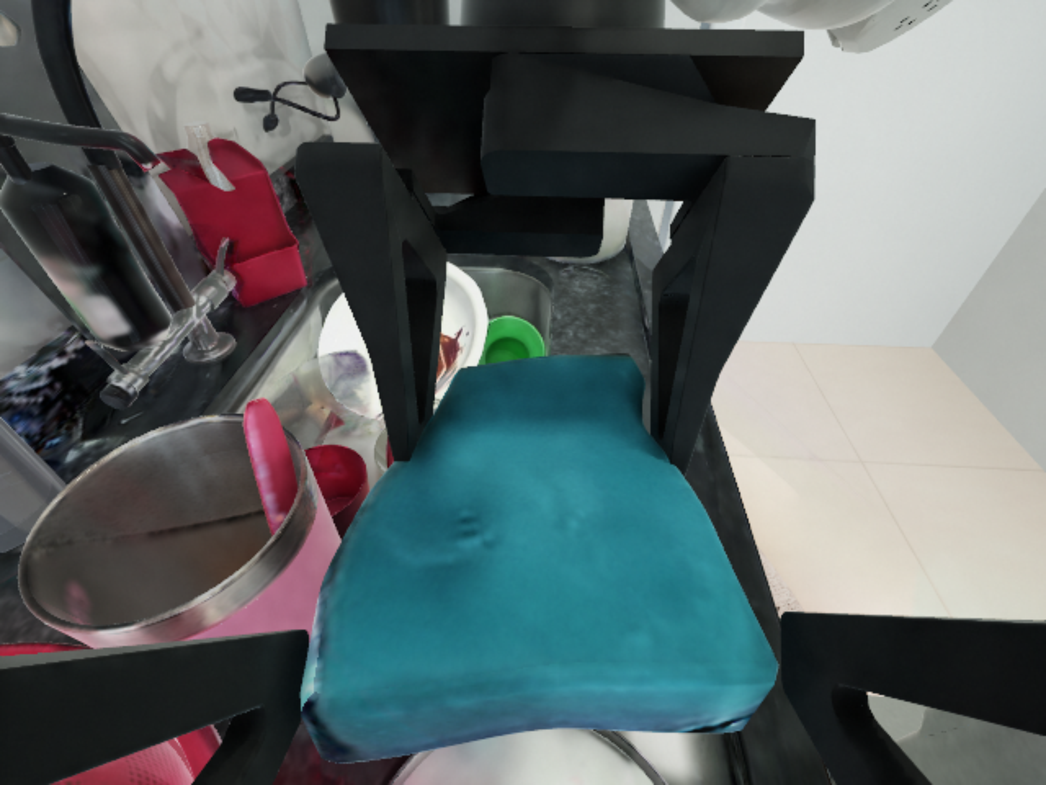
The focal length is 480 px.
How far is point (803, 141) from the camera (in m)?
0.098
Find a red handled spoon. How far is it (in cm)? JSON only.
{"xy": [278, 494], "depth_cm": 19.8}
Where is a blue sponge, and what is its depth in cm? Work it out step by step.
Location: (618, 556)
Edge pixels: (326, 569), (719, 537)
Size in pixels = √((719 − 326)² + (569 − 537)²) = 394 px
Actual size ≈ 7.8 cm
Depth = focal length × actual size ÷ size in pixels = 480 × 7.8 ÷ 394 = 9.5 cm
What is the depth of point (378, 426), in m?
0.616
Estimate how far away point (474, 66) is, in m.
0.107
